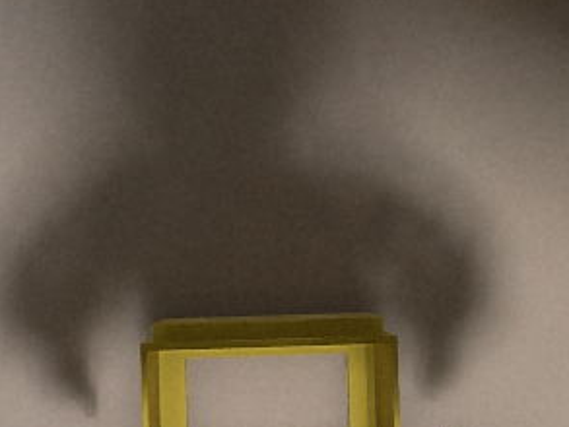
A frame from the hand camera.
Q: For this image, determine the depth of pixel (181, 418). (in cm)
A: 24.1cm.
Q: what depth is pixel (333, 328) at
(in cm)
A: 21.8cm.
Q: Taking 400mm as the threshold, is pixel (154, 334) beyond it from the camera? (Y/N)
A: N.
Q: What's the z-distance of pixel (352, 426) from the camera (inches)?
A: 9.6in.
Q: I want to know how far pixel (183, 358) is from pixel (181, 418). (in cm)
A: 1.7cm.
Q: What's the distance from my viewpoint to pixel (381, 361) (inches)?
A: 9.1in.
